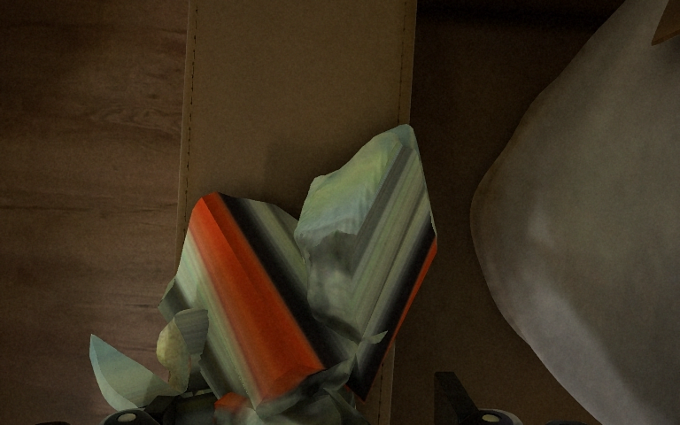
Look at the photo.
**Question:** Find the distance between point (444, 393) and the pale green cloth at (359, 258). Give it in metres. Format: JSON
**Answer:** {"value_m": 0.055}

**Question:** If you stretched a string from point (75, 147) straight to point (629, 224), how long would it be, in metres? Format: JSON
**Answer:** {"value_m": 0.971}

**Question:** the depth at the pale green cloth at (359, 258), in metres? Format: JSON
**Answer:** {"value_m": 0.149}

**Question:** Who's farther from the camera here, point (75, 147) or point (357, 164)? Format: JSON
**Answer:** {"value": "point (75, 147)"}

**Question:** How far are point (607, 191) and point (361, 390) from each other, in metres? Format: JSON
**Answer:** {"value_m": 0.096}

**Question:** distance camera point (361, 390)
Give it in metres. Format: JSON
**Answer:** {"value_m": 0.158}

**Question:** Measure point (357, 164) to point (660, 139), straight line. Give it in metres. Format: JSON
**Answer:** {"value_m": 0.088}

